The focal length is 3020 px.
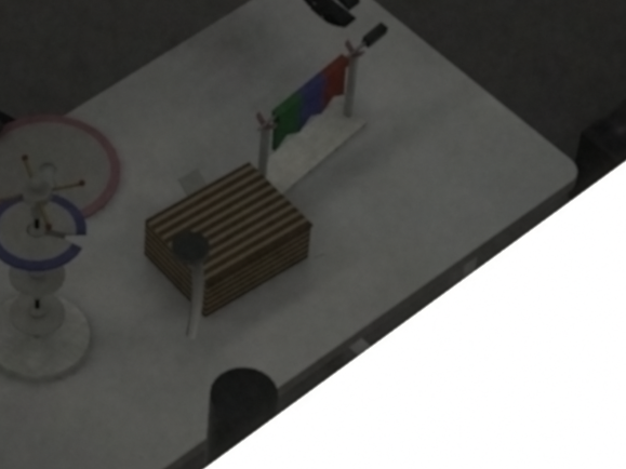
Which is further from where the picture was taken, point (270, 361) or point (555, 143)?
point (555, 143)

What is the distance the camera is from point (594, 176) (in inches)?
218.32

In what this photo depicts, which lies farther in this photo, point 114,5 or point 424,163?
point 114,5

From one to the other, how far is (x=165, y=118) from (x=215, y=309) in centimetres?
38.9

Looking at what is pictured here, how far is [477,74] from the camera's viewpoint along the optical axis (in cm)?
583.1

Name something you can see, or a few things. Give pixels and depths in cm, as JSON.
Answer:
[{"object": "round plate", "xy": [47, 254], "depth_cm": 419.3}, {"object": "stand", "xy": [25, 337], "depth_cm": 439.5}]

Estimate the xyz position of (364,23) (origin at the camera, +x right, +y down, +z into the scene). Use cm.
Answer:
(8.3, -34.0, 486.3)

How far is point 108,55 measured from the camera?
228.34 inches

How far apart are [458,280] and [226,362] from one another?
2.042 ft

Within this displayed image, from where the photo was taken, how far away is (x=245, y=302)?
4481 millimetres

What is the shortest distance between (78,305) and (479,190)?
0.656 metres

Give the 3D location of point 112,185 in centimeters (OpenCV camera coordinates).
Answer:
(-30.4, -7.5, 460.0)

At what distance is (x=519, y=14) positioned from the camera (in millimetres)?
5940

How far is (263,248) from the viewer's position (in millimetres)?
4444

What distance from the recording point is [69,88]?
5740 mm

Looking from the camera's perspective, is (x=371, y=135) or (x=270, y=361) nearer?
(x=270, y=361)

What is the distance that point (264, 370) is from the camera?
440.2 cm

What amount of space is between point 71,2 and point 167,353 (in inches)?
63.79
